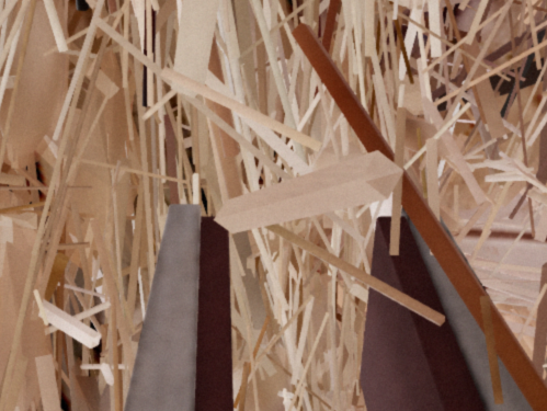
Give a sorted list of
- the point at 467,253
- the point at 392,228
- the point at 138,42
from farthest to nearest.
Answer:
the point at 467,253, the point at 138,42, the point at 392,228

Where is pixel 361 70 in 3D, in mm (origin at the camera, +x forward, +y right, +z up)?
(134, 14, 22)

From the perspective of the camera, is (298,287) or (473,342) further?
(298,287)

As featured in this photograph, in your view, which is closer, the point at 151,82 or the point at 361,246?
the point at 151,82

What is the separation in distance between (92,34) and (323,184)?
7.3cm

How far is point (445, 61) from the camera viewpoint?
0.509 feet

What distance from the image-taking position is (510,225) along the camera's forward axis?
0.714 ft

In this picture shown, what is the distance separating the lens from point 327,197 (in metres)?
0.04

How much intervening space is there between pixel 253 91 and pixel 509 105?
59 millimetres

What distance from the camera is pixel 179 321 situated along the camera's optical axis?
0.07 meters

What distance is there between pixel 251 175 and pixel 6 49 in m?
0.05

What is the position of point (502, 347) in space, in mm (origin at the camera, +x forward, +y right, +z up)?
(54, 15, -9)

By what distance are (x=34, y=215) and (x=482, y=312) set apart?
101 mm

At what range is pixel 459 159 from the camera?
14.3 centimetres

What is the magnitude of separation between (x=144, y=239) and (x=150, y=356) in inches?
3.27

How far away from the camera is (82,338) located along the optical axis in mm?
142

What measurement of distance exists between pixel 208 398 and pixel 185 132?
109 millimetres

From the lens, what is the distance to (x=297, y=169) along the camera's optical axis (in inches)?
2.48

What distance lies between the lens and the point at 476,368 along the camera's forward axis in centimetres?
6.8

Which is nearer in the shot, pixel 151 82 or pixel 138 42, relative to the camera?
pixel 151 82

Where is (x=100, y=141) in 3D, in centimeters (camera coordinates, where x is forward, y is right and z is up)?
(13.7, -2.9, 1.1)

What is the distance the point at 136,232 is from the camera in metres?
0.15

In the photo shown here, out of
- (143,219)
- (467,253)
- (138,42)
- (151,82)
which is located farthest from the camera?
(467,253)
